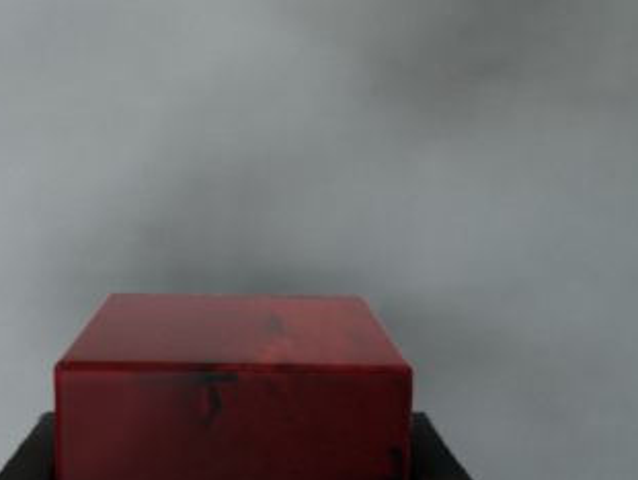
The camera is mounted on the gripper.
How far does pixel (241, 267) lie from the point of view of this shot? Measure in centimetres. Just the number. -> 19.1
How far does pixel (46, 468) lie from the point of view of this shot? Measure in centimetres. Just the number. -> 12.0
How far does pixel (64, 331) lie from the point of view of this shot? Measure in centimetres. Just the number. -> 19.2
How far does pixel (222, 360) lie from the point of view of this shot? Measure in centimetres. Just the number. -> 12.0
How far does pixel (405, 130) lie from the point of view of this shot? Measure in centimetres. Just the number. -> 18.7
